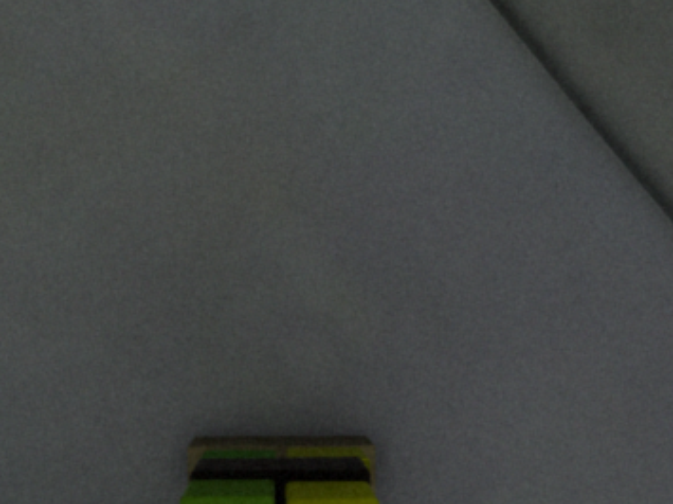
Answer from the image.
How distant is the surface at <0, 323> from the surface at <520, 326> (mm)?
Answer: About 220 millimetres
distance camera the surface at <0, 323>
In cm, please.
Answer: About 15.7 centimetres
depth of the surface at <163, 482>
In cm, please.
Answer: About 15.6 centimetres
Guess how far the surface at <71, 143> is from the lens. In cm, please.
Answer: About 17.5 centimetres
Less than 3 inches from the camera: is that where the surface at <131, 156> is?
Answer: Nope
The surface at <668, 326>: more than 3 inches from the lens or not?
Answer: Yep
